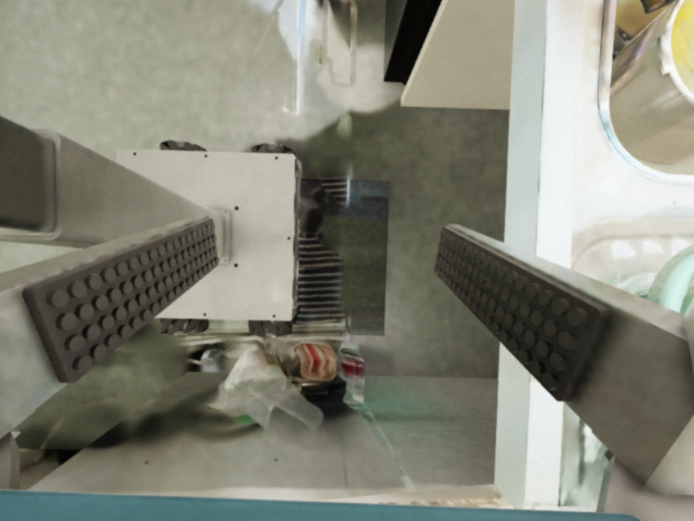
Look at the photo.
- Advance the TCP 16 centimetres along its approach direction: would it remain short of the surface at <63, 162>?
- yes
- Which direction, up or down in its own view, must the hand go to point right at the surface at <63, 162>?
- up
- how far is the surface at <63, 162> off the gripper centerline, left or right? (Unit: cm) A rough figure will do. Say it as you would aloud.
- left: thirty-five centimetres
